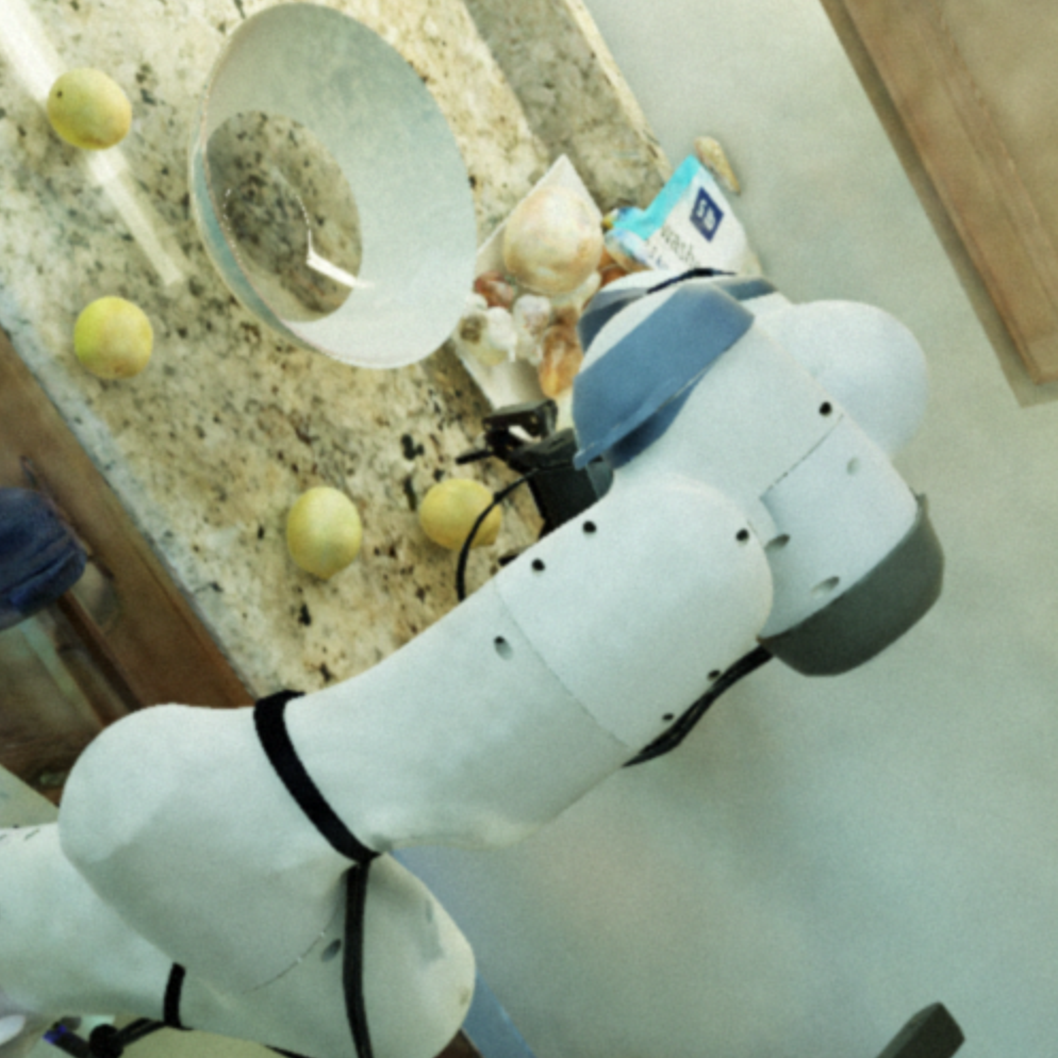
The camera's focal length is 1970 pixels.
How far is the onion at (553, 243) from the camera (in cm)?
173.3
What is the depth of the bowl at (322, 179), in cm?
152.5
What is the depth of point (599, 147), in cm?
184.5
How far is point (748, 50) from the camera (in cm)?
172.4
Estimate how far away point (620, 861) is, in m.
2.498
